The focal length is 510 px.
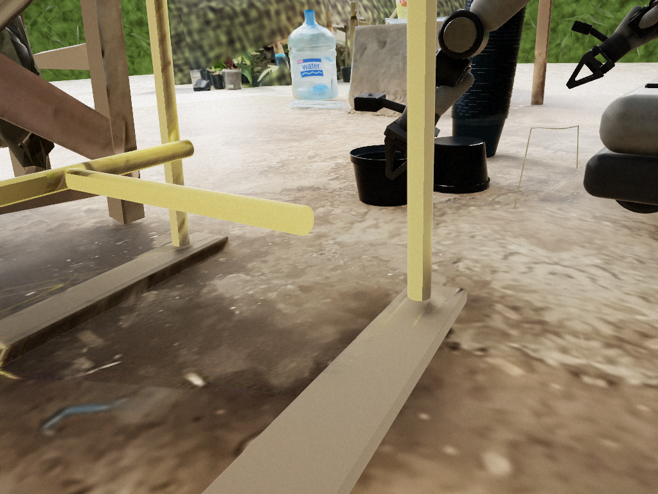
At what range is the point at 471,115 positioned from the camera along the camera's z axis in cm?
125.0

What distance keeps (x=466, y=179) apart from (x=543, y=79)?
1556 millimetres

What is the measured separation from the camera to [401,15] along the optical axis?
2320 mm

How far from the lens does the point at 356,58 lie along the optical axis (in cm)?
215.8

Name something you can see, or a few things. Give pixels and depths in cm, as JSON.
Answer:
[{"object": "brown wooden stick", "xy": [539, 92], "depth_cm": 227.7}, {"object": "clear water bottle", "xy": [315, 79], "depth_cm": 272.6}]

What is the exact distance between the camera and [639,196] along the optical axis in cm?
74.6

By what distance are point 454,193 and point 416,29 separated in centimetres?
59.4

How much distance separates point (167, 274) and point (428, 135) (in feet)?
1.283

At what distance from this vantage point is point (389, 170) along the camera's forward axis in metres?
0.879

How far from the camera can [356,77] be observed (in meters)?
2.187

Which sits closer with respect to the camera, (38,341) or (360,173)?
(38,341)

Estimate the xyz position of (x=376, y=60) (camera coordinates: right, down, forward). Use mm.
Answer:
(197, -769, 2092)

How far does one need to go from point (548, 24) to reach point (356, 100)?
1.768 meters

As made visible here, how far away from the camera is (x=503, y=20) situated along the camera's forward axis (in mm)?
704

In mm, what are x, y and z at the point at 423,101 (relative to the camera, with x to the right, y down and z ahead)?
(87, -134, 468)

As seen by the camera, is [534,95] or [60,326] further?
[534,95]

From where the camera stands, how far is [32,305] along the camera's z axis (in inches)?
22.93

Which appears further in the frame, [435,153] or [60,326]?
[435,153]
